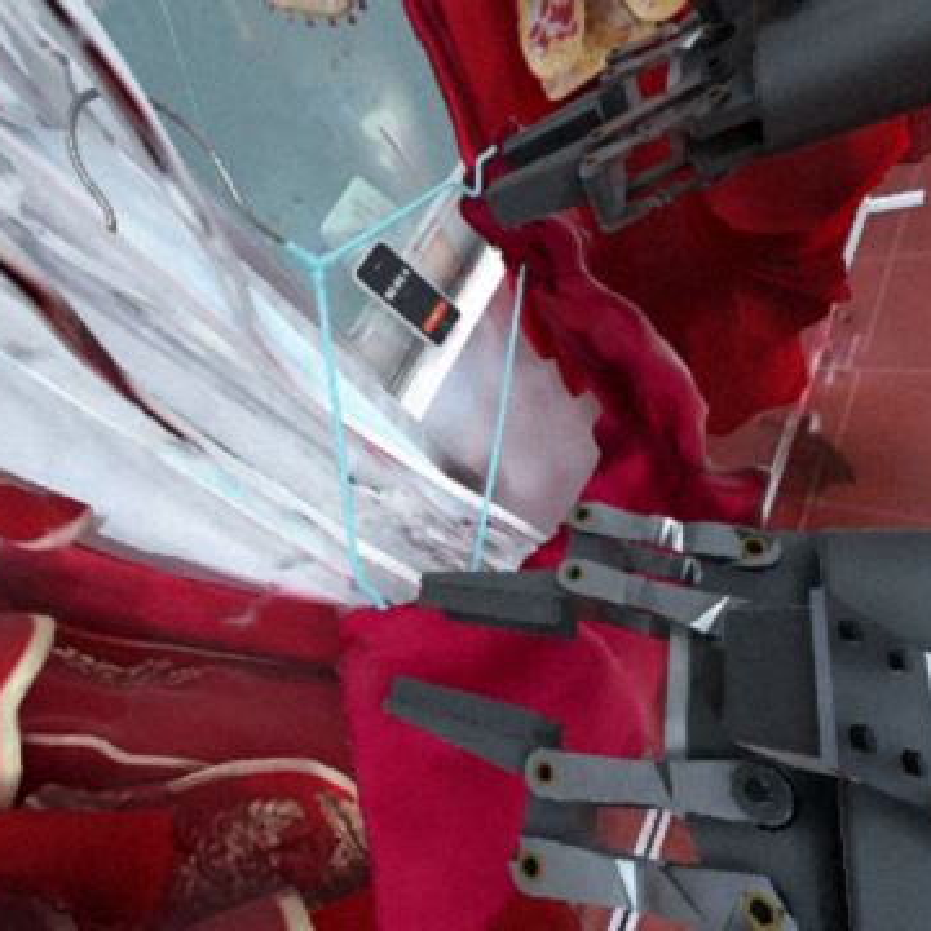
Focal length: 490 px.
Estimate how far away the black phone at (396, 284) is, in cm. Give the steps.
True size ≈ 16.9 cm
Endpoints: (363, 256), (452, 332)
Size in pixels = √((452 − 363)² + (332 − 256)²) = 117 px
Distance = focal length × true size / size in pixels = 490 × 16.9 / 117 = 70.8 cm
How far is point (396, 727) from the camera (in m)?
0.182
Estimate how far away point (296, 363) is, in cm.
28.4
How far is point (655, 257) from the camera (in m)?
0.594
